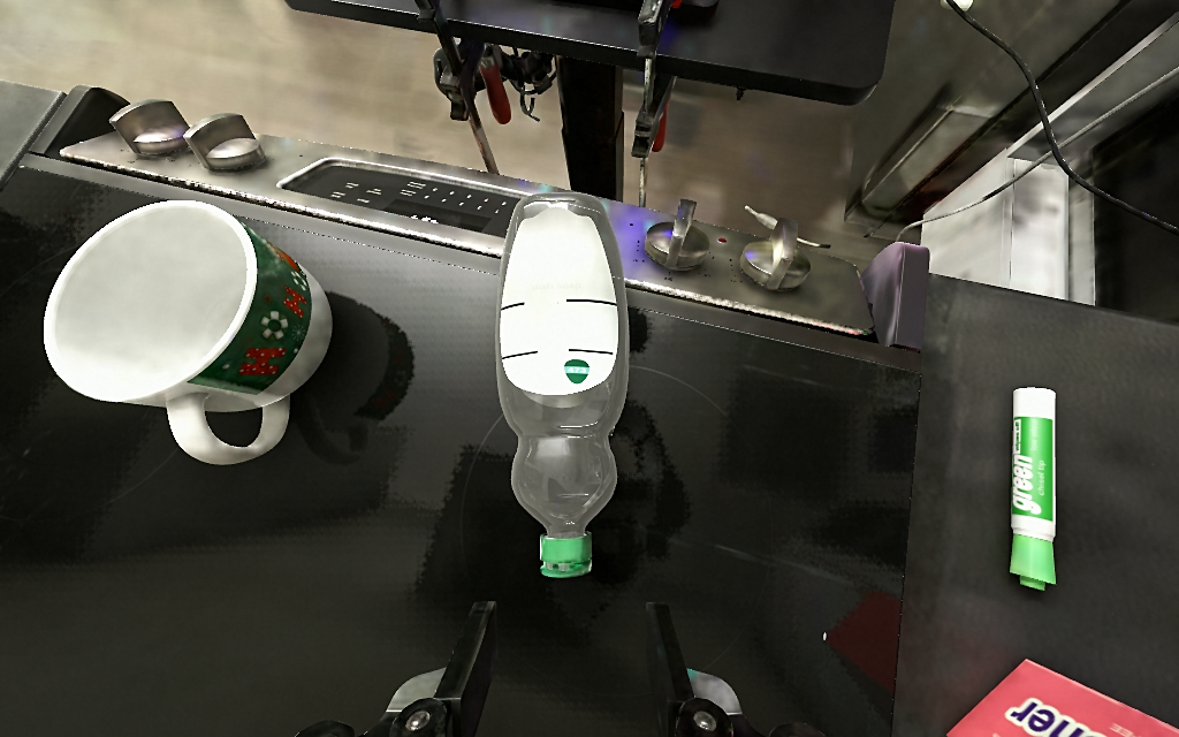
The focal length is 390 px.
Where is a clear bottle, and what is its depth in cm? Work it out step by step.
Location: (563, 386)
Endpoints: (562, 192), (562, 538)
Size in pixels = 538 - 192 = 346 px
Actual size ≈ 21.3 cm
Distance from the camera = focal length × actual size / size in pixels = 390 × 21.3 / 346 = 24.0 cm
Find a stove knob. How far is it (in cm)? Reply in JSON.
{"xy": [679, 234], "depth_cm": 28.5}
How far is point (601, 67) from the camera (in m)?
0.466
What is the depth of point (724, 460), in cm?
26.5
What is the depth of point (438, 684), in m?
0.106
